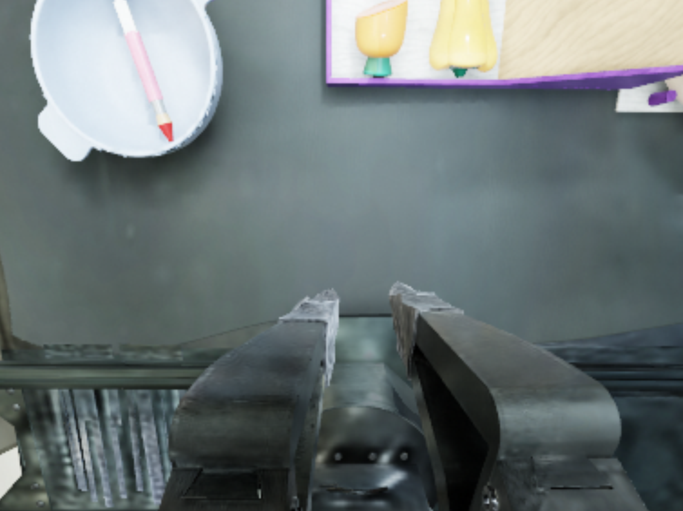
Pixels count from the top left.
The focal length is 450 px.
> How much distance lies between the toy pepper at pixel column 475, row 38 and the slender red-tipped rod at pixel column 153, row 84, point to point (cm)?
22.6 centimetres
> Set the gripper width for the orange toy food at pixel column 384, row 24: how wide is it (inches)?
1.3 inches
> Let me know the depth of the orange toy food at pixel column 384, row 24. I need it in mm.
299 millimetres
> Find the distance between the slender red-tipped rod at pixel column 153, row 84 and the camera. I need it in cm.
31.6 centimetres
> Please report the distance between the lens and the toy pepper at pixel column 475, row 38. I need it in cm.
31.2 centimetres
